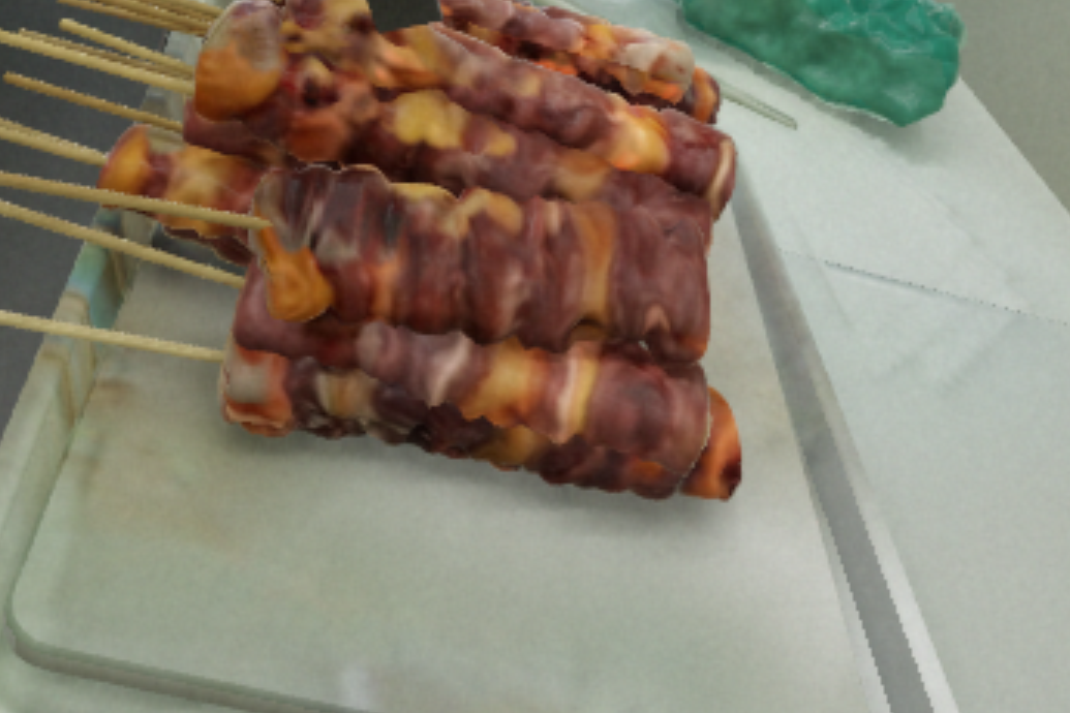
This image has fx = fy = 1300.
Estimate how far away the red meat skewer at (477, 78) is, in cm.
51.2
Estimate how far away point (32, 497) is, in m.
0.414
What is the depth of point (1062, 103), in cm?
148.8
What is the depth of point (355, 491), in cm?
46.0
